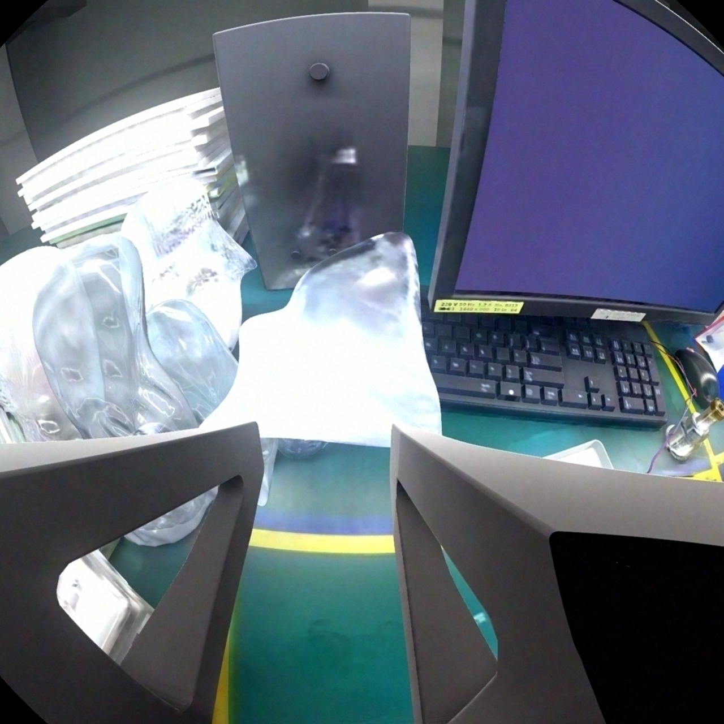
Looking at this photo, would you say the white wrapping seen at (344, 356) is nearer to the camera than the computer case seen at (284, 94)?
yes
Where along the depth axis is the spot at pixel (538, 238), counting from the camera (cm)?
21.7 cm
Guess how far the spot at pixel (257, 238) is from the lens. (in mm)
366 mm
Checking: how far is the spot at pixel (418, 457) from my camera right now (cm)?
4.2 cm
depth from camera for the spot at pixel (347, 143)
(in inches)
11.1 in
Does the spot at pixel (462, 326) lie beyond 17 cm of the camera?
yes
